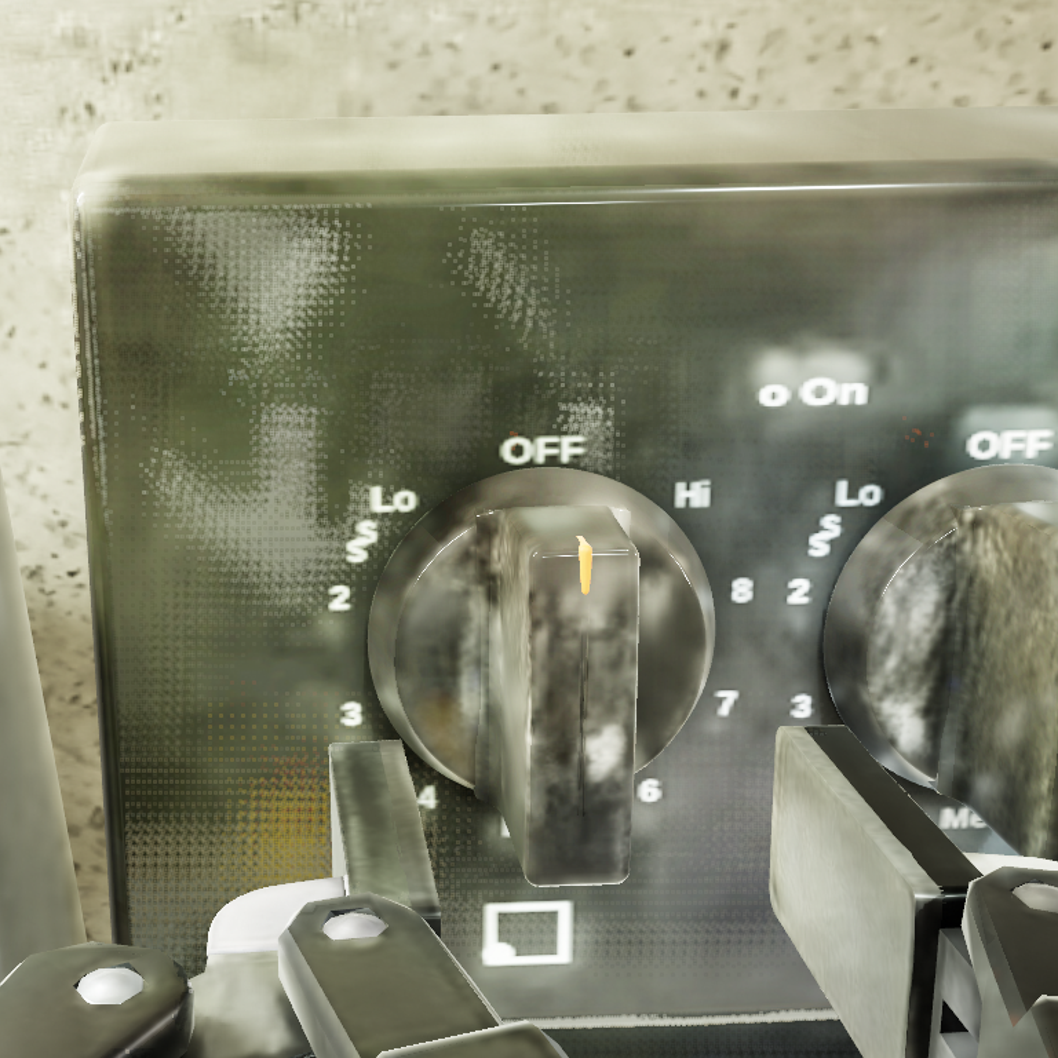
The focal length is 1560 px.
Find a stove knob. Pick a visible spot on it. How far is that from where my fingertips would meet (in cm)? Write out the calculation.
Where the fingertips would meet: pixel (584, 815), depth ≈ 16.8 cm
Stove knob: pixel (602, 637), depth ≈ 20.7 cm
Ahead = object depth − fingertip depth = 20.7 − 16.8 = 3.9 cm
Right of the fingertips ≈ 0.8 cm
Down from the fingertips ≈ -1.7 cm
Total distance = √(ahead² + right² + down²) = √(3.9² + 0.8² + (-1.7)²) = 4.3 cm
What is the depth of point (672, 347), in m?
0.236
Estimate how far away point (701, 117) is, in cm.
25.8
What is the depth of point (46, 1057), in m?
0.104
